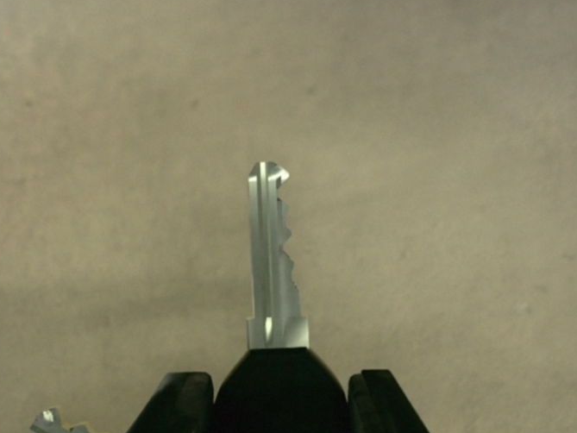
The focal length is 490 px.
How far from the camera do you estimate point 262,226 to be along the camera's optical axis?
80 mm

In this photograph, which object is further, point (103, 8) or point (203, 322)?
point (203, 322)

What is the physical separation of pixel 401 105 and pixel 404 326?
0.062m

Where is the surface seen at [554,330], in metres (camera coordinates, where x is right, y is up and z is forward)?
(0.077, -0.033, 0.141)

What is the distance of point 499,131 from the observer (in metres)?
0.126

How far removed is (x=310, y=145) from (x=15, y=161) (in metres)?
0.075

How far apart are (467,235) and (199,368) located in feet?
0.277

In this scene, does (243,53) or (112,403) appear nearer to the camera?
(243,53)

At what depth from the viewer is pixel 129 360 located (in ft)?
0.455

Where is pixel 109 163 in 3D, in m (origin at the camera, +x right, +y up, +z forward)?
(-0.046, 0.013, 0.125)

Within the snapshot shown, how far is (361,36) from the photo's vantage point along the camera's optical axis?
12.0cm

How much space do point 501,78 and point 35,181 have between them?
0.121m

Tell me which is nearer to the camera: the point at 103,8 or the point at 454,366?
the point at 103,8

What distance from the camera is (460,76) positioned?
0.123m

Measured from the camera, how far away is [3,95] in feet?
0.394

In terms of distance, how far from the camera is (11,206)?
0.127 metres

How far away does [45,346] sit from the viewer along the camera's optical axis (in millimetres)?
137
